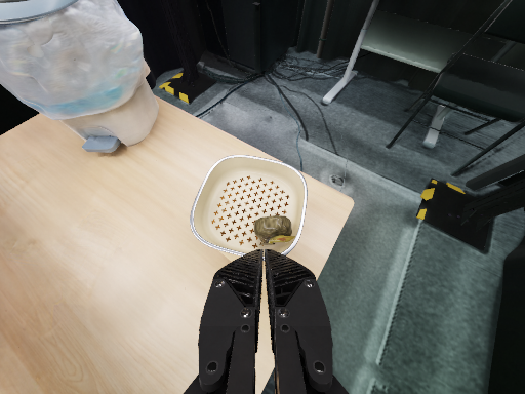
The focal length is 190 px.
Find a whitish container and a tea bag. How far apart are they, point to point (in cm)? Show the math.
Whitish container: at (93, 43), depth ≈ 29.8 cm
Tea bag: at (272, 226), depth ≈ 21.9 cm
Difference across the image ≈ 38.5 cm
Depth difference = 29.8 - 21.9 = 7.9 cm
Distance = √(difference across the image² + depth difference²) = √(38.5² + 7.9²) = 39.3 cm
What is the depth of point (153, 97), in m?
0.49
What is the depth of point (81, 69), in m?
0.30
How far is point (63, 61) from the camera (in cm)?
28.3
